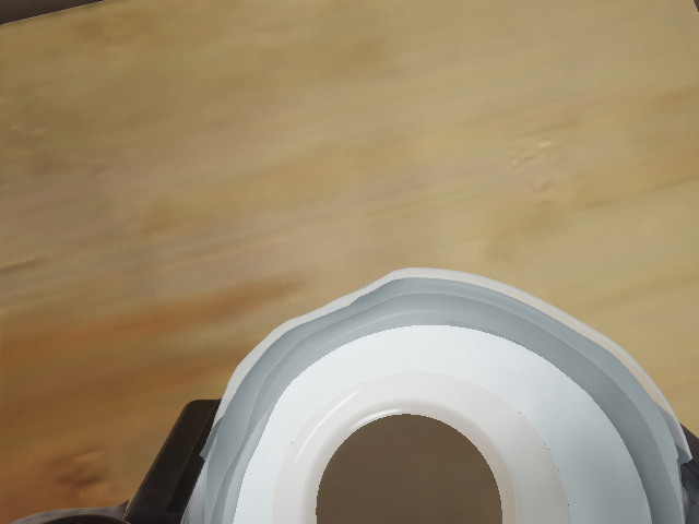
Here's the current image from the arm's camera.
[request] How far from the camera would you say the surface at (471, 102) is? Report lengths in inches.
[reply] About 7.5 in.
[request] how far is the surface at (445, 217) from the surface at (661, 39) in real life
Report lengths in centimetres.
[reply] About 7.5 cm.
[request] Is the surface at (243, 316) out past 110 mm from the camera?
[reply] Yep.
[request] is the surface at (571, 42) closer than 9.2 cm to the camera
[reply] Nope.
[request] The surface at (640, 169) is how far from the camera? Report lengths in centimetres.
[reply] About 18.7 cm.
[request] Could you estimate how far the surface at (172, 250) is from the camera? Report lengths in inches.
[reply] About 7.1 in.
